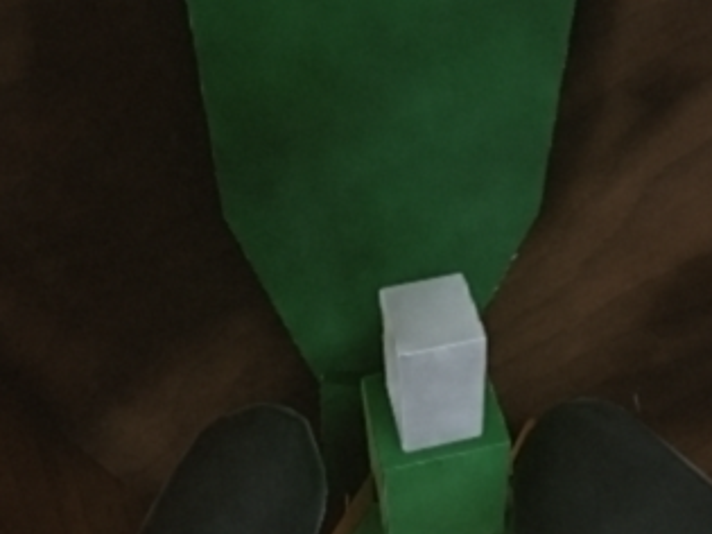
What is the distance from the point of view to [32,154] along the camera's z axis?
10.4 centimetres

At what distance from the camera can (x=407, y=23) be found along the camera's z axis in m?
0.078

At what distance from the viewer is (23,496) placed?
0.125 meters

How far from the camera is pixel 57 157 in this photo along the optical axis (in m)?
0.103

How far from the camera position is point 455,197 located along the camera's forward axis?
0.294ft

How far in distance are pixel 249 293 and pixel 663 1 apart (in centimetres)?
6.2

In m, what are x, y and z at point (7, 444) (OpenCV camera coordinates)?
(-0.048, 0.024, 0.126)

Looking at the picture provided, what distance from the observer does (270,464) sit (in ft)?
0.303

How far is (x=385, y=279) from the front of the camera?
0.096 metres

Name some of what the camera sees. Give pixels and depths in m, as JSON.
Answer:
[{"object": "fan blade", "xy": [378, 91], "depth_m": 0.082}]

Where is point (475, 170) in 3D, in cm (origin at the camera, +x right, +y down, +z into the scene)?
(1.3, -1.0, 8.8)

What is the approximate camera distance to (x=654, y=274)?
0.324 feet
